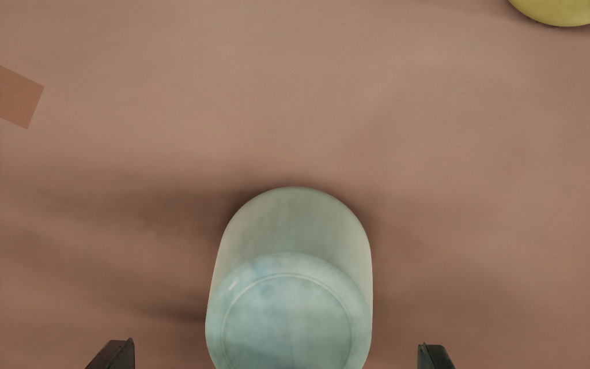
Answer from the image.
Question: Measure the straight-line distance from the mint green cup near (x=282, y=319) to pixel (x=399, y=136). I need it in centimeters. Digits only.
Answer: 11.4

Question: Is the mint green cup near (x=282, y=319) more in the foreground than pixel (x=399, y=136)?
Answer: yes

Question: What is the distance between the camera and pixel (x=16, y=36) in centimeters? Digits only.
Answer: 23.5

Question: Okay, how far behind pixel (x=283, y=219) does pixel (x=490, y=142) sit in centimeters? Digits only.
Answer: 4.2

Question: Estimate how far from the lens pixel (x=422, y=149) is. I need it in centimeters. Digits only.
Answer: 23.8

